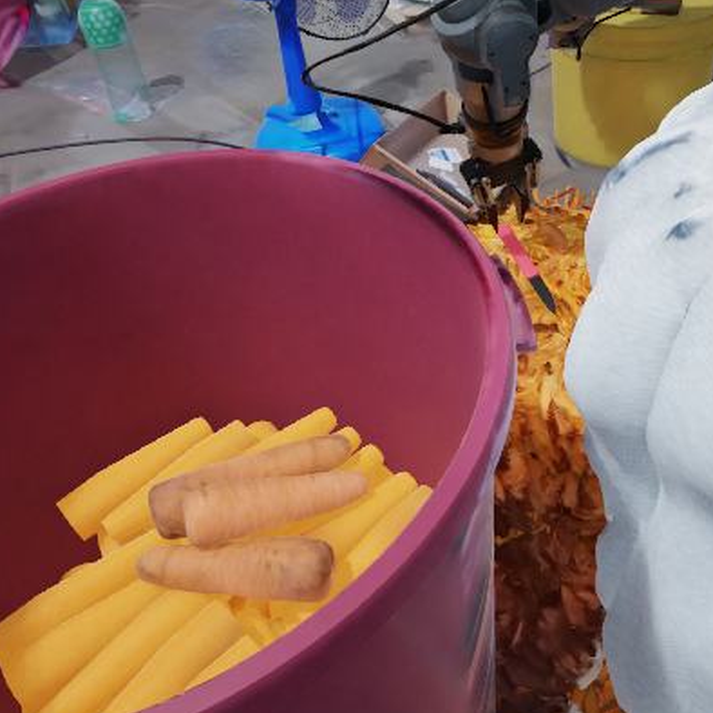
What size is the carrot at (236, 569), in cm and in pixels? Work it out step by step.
Physical span ≈ 15.1 cm
Opposite edges: (136, 569), (336, 569)
Span in pixels = 336 - 136 = 200 px
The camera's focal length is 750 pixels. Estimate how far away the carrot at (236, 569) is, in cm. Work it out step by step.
Depth = focal length · physical span / span in pixels = 750 · 15.1 / 200 = 56.6 cm
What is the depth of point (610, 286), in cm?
40.0
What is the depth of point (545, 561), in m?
0.840
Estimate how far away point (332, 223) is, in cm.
58.9
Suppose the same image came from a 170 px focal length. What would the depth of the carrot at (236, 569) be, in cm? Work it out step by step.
Depth = focal length · physical span / span in pixels = 170 · 15.1 / 200 = 12.8 cm
